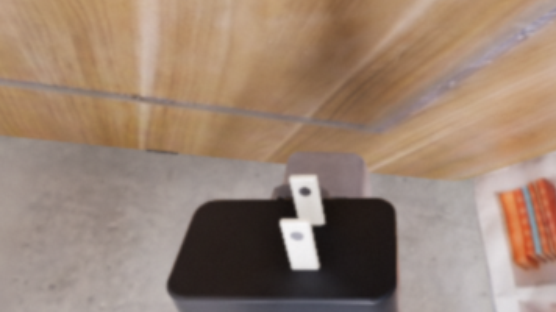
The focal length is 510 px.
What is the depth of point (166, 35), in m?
0.399
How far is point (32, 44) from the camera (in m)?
0.419
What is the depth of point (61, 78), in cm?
48.8
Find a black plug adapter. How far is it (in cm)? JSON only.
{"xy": [327, 245], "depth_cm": 12.1}
